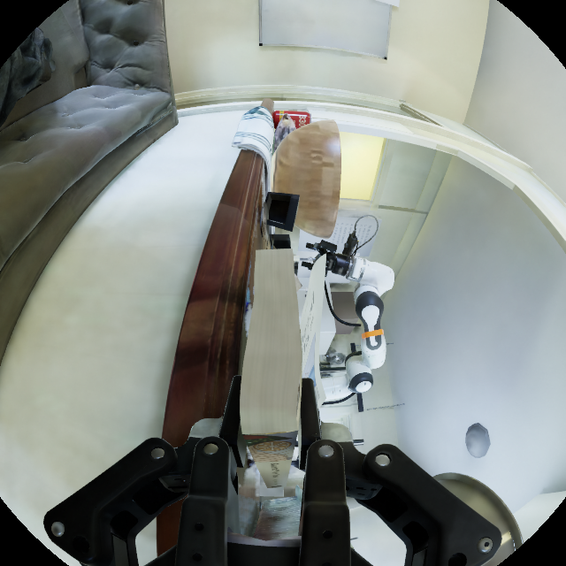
Q: Which horizontal and vertical shift centers the end effector on point [200, 294]? Tell me briefly.
A: Slide 5.4 cm to the left and 2.5 cm up.
Q: To center the gripper on the striped dish towel at [254, 123], go left or right? Tell me briefly.
A: From what I can see, left.
Q: How far apart are the fingertips and point [189, 302]? Tell me briefly.
A: Something like 8.8 cm.
Q: 80 cm forward along the gripper axis — would that still leave it short of the striped dish towel at [254, 123]? True or false?
A: false
Q: How far left/right must the TCP travel to sit in line with point [139, 420]? Tell me briefly.
A: 12.4 cm to the left or so.
Q: How far should I advance the hand so its fingertips are level with the black box at [275, 202]? Tell me briefly.
A: Estimated 27.7 cm.
